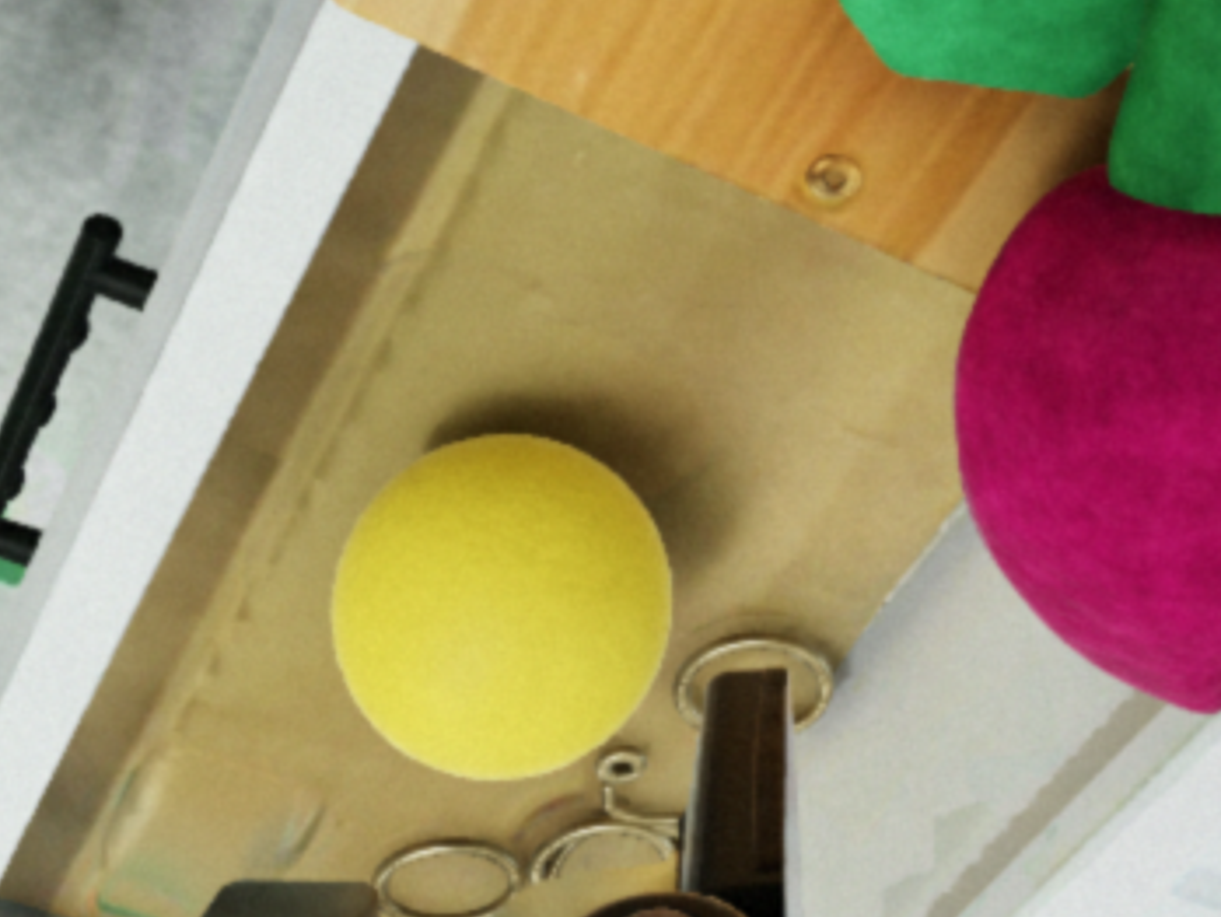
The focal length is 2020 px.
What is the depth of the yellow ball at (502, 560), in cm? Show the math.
True span ≈ 6.1 cm
Edges: (502, 434), (502, 780)
Span in pixels = 780 − 434 = 346 px
Distance = focal length × true span / span in pixels = 2020 × 6.1 / 346 = 35.6 cm
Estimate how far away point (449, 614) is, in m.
0.342
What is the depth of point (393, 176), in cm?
35.1
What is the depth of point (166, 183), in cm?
93.4
